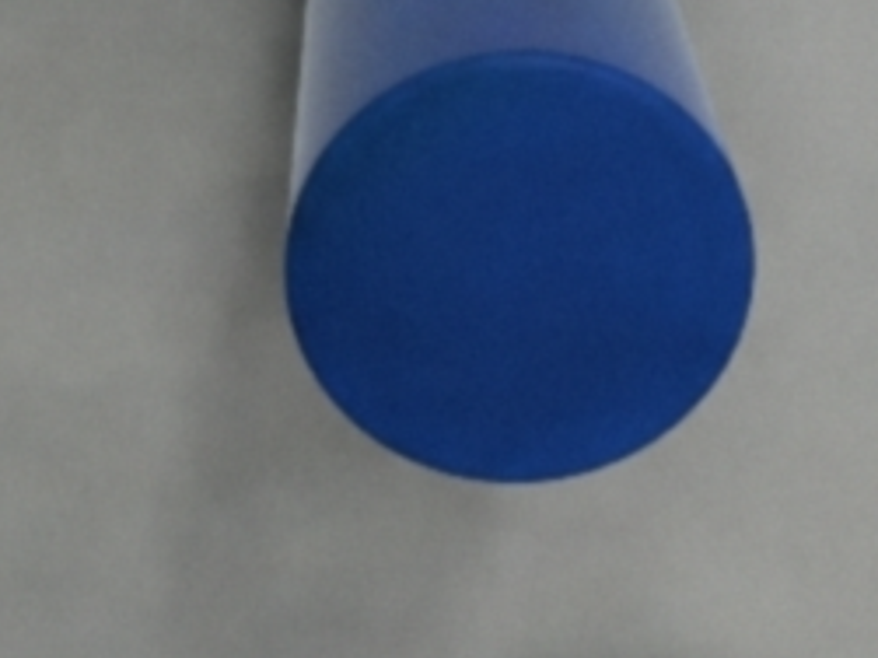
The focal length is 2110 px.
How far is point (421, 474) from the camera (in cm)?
21.0
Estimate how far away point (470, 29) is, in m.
0.128
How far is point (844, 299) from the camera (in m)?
0.199
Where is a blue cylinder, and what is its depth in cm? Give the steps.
Pixel: (508, 250)
Edge pixels: (287, 214), (702, 75)
Span in the image = √((702 - 287)² + (214 - 75)²) = 438 px
Actual span ≈ 2.9 cm
Distance from the camera = focal length × actual span / span in the image = 2110 × 2.9 / 438 = 14.0 cm
